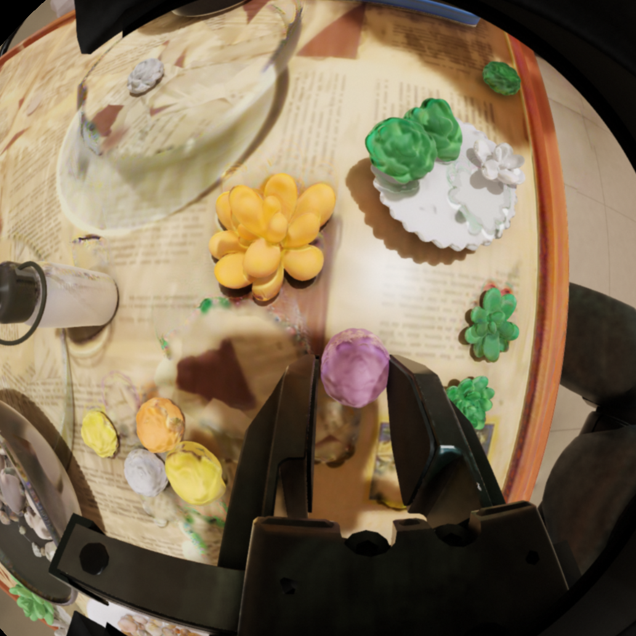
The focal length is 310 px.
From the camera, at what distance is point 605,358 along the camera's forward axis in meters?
0.171

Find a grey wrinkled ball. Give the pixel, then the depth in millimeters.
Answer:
(152, 474), 126 millimeters

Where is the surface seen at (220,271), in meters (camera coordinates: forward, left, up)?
(0.119, 0.039, 0.019)

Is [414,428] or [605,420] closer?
[414,428]

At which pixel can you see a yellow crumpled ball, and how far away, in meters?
[98, 434], 0.130 meters

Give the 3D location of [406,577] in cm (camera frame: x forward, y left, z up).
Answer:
(2.1, -0.8, -2.5)

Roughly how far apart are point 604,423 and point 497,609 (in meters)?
0.276

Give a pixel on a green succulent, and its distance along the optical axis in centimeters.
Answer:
[490,330], 12.3 centimeters

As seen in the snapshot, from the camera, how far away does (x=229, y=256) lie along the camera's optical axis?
0.124 m

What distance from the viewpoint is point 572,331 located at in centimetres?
20.1

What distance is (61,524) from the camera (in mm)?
95

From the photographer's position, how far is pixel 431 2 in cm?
12.4

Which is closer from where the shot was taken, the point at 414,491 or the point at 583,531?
the point at 414,491

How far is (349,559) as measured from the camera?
0.078 feet

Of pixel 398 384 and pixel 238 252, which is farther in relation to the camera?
pixel 238 252

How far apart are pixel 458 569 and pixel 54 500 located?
18.4 centimetres

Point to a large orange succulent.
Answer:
(254, 237)

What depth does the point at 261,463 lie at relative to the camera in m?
0.060

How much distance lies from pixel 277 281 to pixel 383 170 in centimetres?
6.1

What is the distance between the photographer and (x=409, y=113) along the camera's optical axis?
106mm
